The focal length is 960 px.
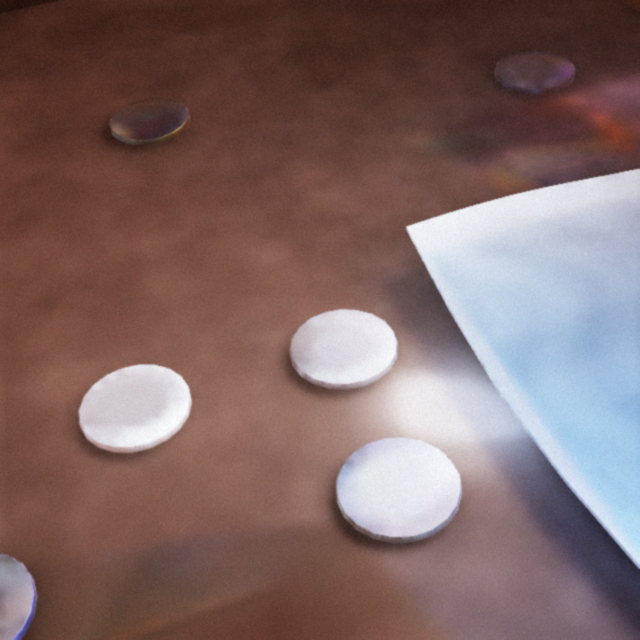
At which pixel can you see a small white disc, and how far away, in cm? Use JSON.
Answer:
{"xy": [379, 472], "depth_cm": 19.3}

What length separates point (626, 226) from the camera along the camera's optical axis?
231 millimetres

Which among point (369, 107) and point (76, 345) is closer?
point (76, 345)

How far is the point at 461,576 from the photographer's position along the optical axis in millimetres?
178

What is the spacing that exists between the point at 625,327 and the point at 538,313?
1.9cm

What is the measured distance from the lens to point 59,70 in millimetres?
336

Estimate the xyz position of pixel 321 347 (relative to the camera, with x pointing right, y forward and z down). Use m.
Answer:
(0.000, 0.221, 0.006)

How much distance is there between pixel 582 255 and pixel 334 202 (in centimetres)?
7.3

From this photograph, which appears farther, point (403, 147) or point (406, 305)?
point (403, 147)

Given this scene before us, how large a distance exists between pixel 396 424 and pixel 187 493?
0.046 m

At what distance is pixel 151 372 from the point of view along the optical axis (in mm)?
219

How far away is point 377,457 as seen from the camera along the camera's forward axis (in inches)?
7.72

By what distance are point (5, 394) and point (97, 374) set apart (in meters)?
0.021

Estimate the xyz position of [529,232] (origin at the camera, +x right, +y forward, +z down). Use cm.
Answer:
(5.0, 23.1, -2.1)

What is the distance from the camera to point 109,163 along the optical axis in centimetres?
29.0

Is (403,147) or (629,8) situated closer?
(403,147)

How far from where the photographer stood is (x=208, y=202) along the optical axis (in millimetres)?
271

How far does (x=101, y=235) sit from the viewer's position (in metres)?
0.264
